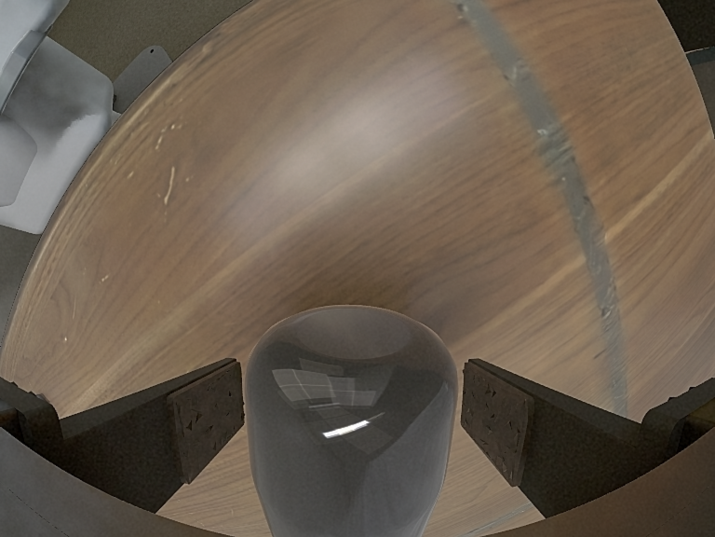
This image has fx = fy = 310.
how far away is the dark grey container @ (374,387) from the camera in this shot
In cm, please. Leave out the unit.
8.3
Between the point at (569,140) and the point at (220,510), what's the distance (cm)? Leave out the unit.
41.1
Of the two, the point at (285,202) and the point at (44,345), which is closest to the camera?
point at (285,202)
